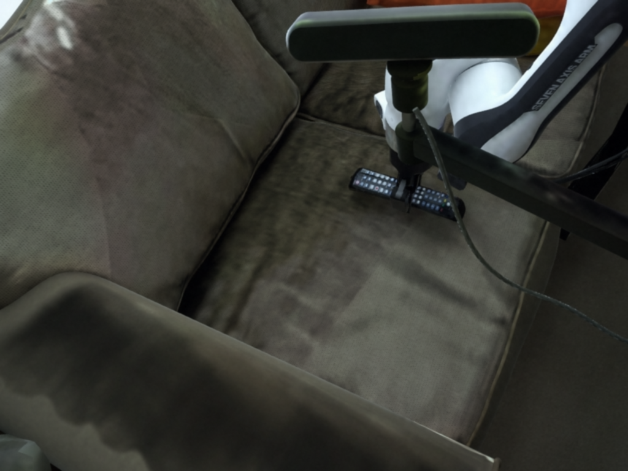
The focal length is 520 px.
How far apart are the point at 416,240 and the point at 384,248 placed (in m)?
0.058

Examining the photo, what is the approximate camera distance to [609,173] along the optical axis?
1.310m

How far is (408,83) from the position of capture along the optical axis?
40.1cm

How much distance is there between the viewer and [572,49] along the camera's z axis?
1.763 ft

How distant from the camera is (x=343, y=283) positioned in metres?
0.923

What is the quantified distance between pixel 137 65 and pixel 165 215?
0.228 m

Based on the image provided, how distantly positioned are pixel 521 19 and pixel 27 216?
24.52 inches

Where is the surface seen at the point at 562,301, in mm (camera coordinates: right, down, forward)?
(641, 170, 1342)

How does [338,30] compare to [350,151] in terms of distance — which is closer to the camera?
[338,30]

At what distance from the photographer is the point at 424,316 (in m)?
0.873

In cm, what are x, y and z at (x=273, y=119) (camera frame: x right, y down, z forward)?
(-7.9, -22.8, 102.1)

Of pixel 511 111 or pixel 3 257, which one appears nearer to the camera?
pixel 511 111

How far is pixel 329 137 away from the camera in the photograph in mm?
1099

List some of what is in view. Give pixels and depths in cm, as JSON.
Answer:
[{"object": "black remote controller", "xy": [376, 180], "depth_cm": 95.5}]

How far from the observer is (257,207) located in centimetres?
103.2

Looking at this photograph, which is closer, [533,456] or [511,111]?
[511,111]

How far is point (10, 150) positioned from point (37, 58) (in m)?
0.139

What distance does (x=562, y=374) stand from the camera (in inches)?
49.42
